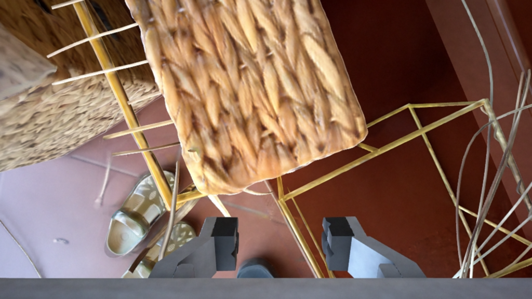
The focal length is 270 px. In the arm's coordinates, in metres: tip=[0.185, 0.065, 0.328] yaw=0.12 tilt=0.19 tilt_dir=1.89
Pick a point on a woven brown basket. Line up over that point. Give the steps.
Woven brown basket: pixel (277, 82)
Where the gripper would land: (277, 143)
Error right in the image ≈ -0.002 m
Error up in the image ≈ 0.079 m
Image right, in the arm's axes = (cos(yaw), sin(yaw)) = (cos(0.12), sin(0.12)) = (0.993, 0.120)
Image up, in the arm's axes = (-sin(yaw), cos(yaw)) = (-0.120, 0.993)
Move = error right × image right + error up × image up = -0.002 × (0.993, 0.120) + 0.079 × (-0.120, 0.993) = (-0.011, 0.078) m
Goal = tip + move = (0.185, 0.065) + (-0.011, 0.078) = (0.174, 0.143) m
Length of the move = √((-0.011)² + 0.078²) = 0.079 m
Lined up already (within 0.02 m)? 0.079 ≥ 0.02, so no
